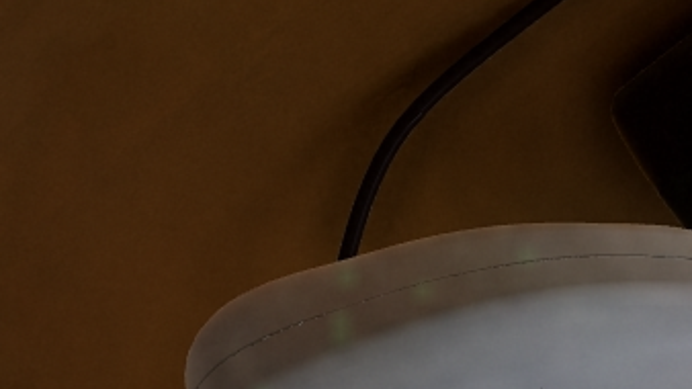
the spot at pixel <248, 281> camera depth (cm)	25.0
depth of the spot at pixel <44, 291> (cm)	25.3
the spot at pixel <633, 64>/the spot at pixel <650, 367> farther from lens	spot at pixel <633, 64>
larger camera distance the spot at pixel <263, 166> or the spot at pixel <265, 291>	spot at pixel <263, 166>
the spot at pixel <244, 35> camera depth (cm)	22.3
